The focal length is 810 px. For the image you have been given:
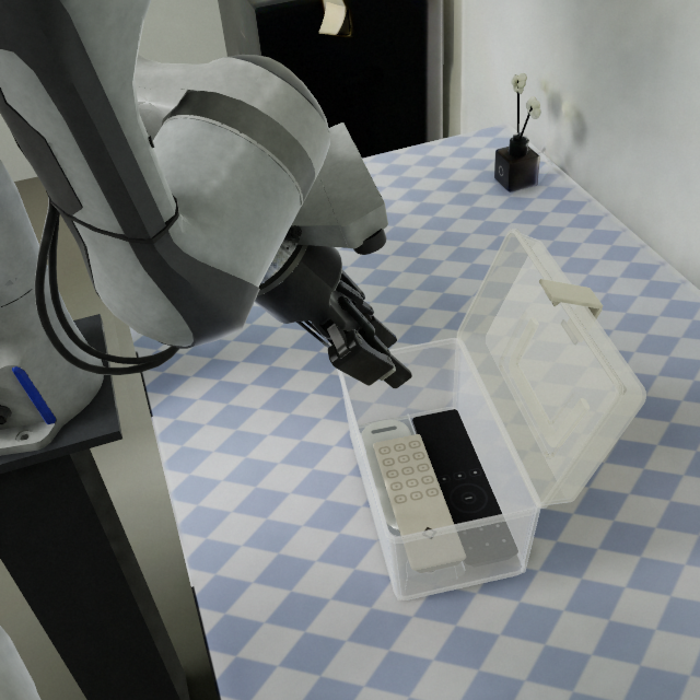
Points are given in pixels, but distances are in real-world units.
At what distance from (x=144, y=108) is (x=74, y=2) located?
183 mm

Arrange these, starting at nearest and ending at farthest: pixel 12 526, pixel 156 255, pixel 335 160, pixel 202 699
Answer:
pixel 156 255 < pixel 335 160 < pixel 12 526 < pixel 202 699

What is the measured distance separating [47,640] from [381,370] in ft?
3.584

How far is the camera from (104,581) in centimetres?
98.1

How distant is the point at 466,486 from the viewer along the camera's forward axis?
0.697 meters

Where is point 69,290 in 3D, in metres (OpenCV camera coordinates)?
(-0.783, -0.166, 2.251)

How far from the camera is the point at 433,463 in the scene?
0.719 meters

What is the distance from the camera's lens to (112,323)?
212.5 centimetres

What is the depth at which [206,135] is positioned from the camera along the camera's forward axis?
451 millimetres

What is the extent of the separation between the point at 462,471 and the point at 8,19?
52.1 cm

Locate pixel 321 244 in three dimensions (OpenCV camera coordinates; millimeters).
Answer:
(-21, -77, 588)

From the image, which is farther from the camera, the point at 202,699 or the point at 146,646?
the point at 202,699

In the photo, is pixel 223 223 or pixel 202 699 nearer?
pixel 223 223

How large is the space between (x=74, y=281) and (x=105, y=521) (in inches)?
57.69

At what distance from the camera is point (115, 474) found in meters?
1.728

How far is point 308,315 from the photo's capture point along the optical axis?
630 millimetres

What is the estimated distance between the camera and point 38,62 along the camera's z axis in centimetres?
31.2
